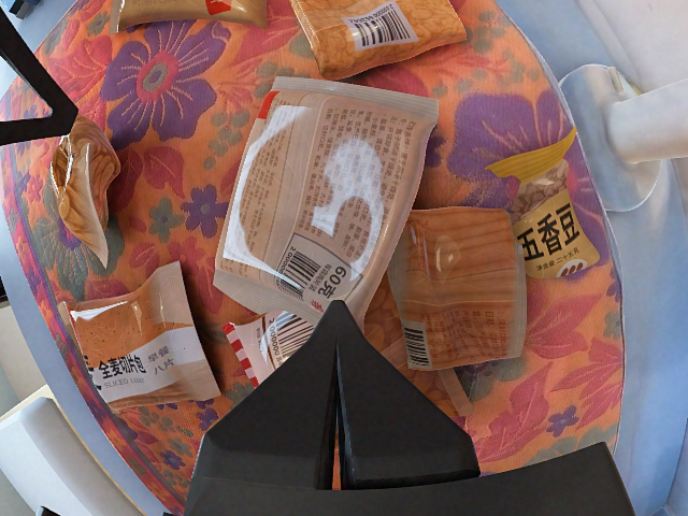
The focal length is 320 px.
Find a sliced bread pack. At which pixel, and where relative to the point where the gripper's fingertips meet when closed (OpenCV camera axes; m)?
[125,340], offset (-0.151, 0.038, 0.068)

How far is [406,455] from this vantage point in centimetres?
3.9

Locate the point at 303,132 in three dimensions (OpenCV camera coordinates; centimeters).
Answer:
(-2.0, -6.1, 14.8)

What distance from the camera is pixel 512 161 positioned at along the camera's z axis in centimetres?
15.9

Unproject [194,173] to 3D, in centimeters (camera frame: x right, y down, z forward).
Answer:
(-9.9, -5.5, 19.0)

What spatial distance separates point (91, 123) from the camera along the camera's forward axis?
164 millimetres

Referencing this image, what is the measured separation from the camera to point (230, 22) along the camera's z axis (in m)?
0.166

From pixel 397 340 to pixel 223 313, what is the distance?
11.6cm

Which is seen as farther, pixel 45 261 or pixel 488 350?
pixel 45 261

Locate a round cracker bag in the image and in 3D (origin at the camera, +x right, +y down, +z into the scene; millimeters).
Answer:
(91,161), at (-159, -61, 152)

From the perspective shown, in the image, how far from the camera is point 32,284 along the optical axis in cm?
22.5

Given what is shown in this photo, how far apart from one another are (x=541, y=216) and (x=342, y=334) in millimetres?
133

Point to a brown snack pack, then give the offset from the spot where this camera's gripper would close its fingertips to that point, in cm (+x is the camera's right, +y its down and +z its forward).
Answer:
[433, 282], offset (4.9, -0.8, 4.5)

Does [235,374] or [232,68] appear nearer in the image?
[232,68]

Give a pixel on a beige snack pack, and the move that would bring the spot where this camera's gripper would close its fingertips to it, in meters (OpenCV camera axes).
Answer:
(300, 177), offset (-0.019, -0.060, 0.039)

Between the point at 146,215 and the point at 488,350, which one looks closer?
the point at 488,350

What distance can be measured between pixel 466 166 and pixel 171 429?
310 millimetres

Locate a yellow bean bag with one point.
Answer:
(545,227)

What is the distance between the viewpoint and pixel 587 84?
5.60 inches

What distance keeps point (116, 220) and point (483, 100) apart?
0.265 m

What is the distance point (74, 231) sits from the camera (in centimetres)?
16.6

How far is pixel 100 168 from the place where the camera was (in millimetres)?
165
